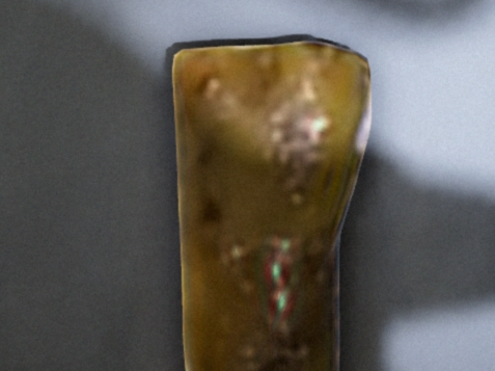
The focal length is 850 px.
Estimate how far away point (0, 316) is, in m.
0.13
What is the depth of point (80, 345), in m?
0.13
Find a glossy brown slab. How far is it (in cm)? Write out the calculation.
Pixel: (309, 126)
Endpoints: (178, 213), (346, 213)
Size in pixels = 346 - 178 = 168 px
Actual size ≈ 2.4 cm
Distance = focal length * actual size / size in pixels = 850 * 2.4 / 168 = 12.1 cm
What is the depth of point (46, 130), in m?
0.13
